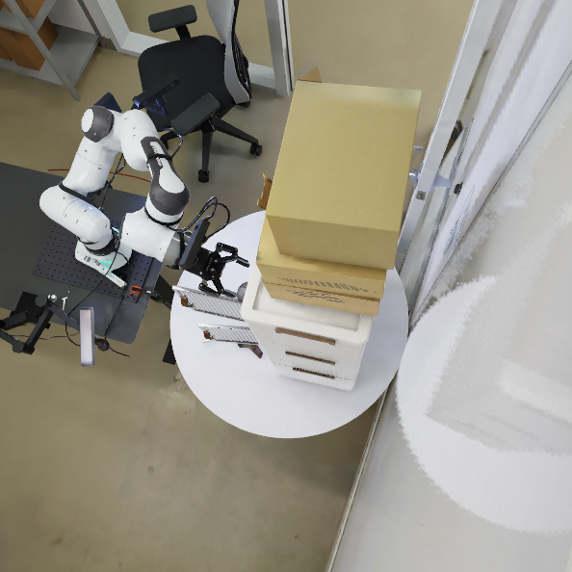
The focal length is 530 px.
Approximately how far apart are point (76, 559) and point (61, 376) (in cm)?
90.5

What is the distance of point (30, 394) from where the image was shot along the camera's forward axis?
2755 millimetres

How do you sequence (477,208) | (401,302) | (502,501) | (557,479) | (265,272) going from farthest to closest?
(401,302) > (477,208) > (265,272) > (502,501) > (557,479)

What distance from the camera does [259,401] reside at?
1940 mm

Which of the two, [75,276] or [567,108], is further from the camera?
[75,276]

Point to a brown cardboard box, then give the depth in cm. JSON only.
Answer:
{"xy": [334, 301], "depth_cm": 112.5}

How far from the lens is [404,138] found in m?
0.867

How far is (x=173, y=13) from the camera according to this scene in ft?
8.801

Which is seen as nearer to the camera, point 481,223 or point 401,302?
point 481,223

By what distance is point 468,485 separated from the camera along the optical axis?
1.733 ft

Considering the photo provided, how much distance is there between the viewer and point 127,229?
4.369 ft

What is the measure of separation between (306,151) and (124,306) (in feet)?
4.530

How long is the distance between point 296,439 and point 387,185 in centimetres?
197.0

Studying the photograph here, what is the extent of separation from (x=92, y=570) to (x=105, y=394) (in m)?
0.839

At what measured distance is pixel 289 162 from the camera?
34.69 inches

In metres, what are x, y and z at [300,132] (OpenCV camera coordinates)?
(0.025, -0.255, 0.897)

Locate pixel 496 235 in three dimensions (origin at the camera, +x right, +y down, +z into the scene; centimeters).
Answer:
(33.6, -8.0, 85.3)

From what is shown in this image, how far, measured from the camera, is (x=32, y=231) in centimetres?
219.3
